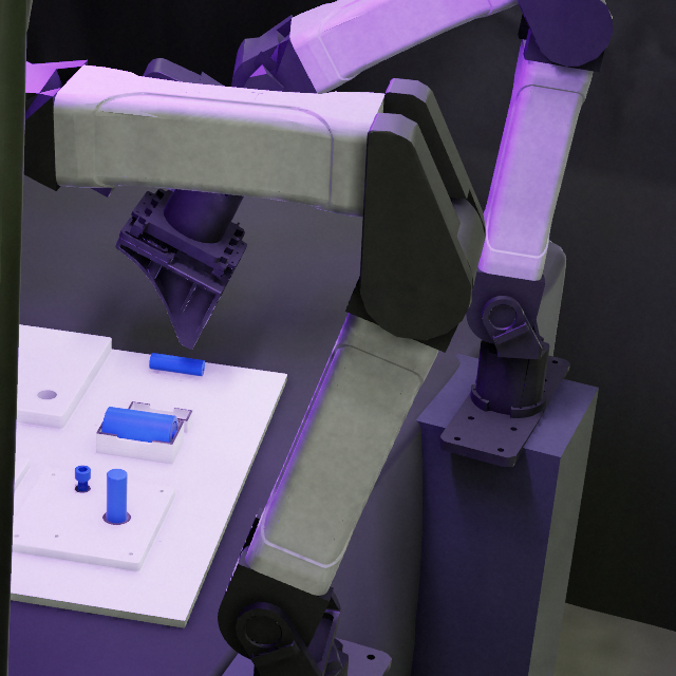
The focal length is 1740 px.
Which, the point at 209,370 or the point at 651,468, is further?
the point at 651,468

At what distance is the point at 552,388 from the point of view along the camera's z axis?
5.305 feet

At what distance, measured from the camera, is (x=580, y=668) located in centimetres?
245.0

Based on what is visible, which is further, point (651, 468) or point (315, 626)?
point (651, 468)

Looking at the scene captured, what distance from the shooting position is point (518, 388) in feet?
5.094

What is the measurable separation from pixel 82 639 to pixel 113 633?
23mm

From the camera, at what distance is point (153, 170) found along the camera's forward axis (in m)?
0.982

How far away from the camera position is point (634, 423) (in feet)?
8.069

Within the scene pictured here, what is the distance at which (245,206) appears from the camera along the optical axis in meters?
1.948

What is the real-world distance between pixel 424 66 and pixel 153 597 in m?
1.374

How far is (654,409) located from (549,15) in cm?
115.8

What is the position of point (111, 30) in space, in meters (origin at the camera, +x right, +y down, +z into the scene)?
(-0.345, -0.469, 2.643)

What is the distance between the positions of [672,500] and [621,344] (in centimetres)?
23.6

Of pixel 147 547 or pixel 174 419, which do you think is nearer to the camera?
pixel 147 547

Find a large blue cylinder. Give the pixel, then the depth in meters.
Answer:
(150, 426), 1.443 meters

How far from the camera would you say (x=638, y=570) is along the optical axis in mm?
2530

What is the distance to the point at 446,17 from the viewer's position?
1.401 meters

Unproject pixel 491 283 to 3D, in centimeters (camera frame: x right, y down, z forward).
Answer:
(13.3, -4.7, 150.2)
